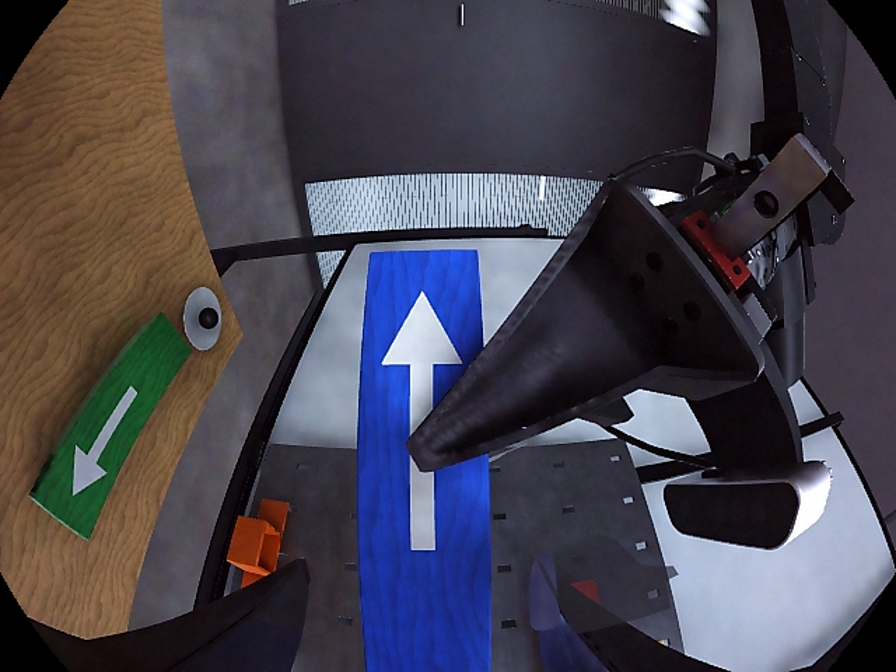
Moving forward 26 cm along where it's aimed, does the hand stay short of the dish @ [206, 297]? Return JSON.

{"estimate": false}

Compute the displacement from the fingertips to pixel [501, 381] in the end-effector frame. Measure in cm. Return JSON. Use signs: + is right and up and forward.

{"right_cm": 2.0, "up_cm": 5.2, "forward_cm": 1.2}

What lateral offset separates the dish from the gripper's fingertips, in cm? Return JSON. Count right as positive.

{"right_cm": -19.4}

Sideways distance, fingertips to the green chute @ [86, 464], in cm? Return JSON. Count right as positive.

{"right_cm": -16.6}

What advance is still needed to bring the fingertips level with the orange square container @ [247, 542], in cm? Return JSON.

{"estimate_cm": 13.9}

Gripper fingertips — closer to pixel [581, 346] or pixel [731, 482]? Return JSON.

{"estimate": "pixel [581, 346]"}

